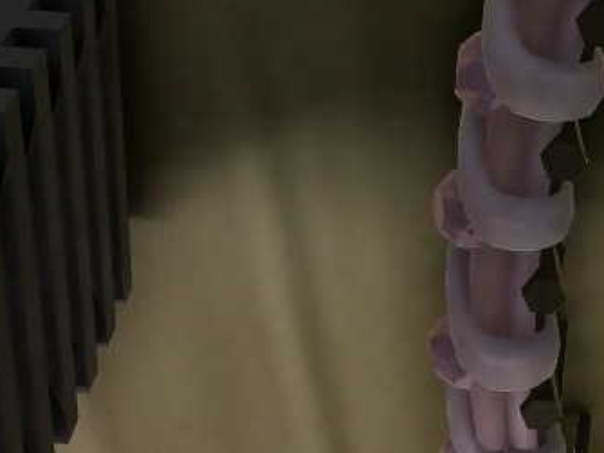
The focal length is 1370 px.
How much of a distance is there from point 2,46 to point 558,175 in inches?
0.97

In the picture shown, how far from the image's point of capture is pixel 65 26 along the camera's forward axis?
0.062m

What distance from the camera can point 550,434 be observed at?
7.0 cm

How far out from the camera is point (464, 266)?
0.066 metres

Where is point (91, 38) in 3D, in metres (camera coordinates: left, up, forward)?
(0.010, 0.009, 0.066)

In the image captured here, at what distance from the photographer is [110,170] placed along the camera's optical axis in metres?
0.073

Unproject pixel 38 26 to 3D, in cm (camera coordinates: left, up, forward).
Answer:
(1.2, 0.9, 6.1)

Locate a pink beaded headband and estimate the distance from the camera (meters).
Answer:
(520, 112), 0.059 meters

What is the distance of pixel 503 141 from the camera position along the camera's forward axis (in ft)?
0.199

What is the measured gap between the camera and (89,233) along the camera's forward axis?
2.76 inches

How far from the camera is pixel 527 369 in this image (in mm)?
65

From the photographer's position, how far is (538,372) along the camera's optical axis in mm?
66
